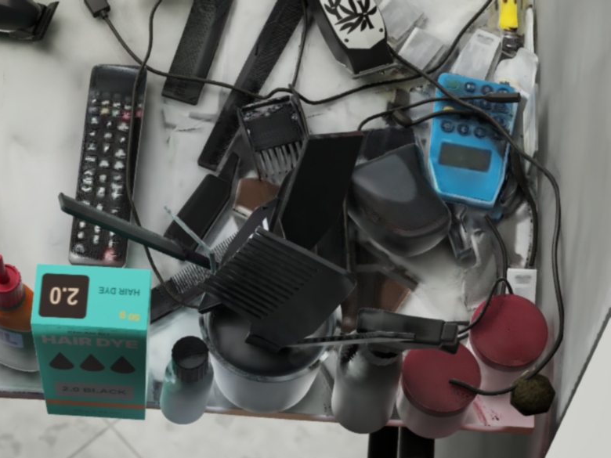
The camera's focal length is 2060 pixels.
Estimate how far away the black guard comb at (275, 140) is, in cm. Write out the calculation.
Physical size ≈ 5.6 cm
Edge pixels: (265, 100), (282, 169)
Size in the image = √((282 − 265)² + (169 − 100)²) = 71 px
Distance from the camera = focal length × physical size / size in the image = 2060 × 5.6 / 71 = 162.5 cm
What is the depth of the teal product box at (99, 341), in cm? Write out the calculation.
Physical size ≈ 7.6 cm
Edge pixels: (33, 338), (149, 344)
Size in the image = √((149 − 33)² + (344 − 338)²) = 116 px
Distance from the camera = focal length × physical size / size in the image = 2060 × 7.6 / 116 = 135.0 cm
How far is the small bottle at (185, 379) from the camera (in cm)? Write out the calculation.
Physical size ≈ 3.4 cm
Edge pixels: (164, 375), (211, 385)
Size in the image = √((211 − 164)² + (385 − 375)²) = 48 px
Distance from the camera = focal length × physical size / size in the image = 2060 × 3.4 / 48 = 145.9 cm
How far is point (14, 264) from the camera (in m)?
1.549
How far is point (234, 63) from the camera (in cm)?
162.6
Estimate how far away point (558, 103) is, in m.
1.521
